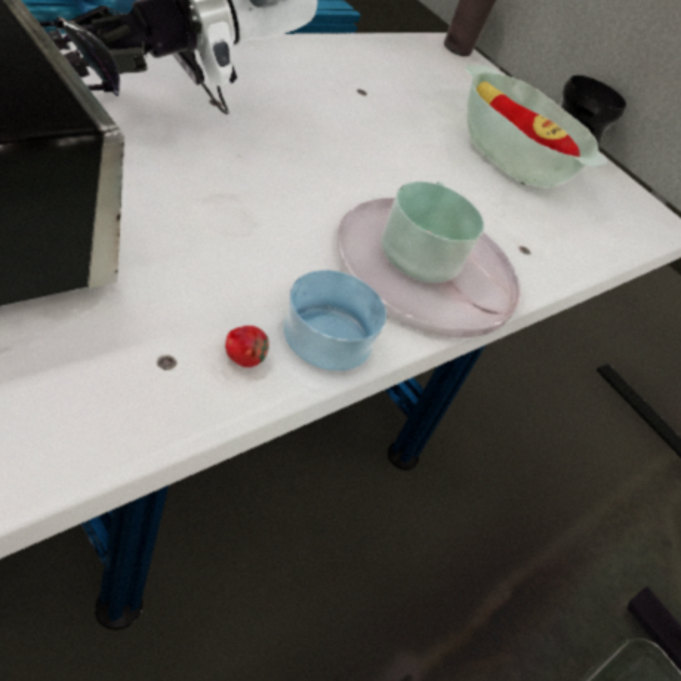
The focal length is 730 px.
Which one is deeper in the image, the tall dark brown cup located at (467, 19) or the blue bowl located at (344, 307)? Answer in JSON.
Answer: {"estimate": "tall dark brown cup"}
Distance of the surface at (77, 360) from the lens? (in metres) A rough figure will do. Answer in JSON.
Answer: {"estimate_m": 0.76}
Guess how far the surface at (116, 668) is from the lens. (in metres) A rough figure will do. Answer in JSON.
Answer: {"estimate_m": 1.13}
